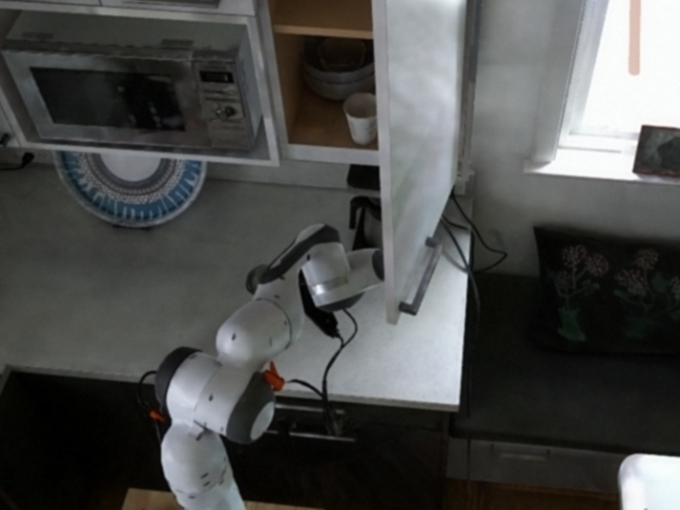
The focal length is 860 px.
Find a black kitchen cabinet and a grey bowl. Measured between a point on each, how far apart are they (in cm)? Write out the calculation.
Black kitchen cabinet: pixel (333, 467), depth ≈ 245.4 cm
Grey bowl: pixel (357, 86), depth ≈ 191.3 cm
Gap across the image ≈ 105.5 cm
Depth gap = 245.4 - 191.3 = 54.1 cm
Straight-line distance = √(gap across the image² + depth gap²) = √(105.5² + 54.1²) = 118.6 cm
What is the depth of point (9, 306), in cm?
222.5
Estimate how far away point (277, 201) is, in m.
2.460
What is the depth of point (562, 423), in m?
2.417
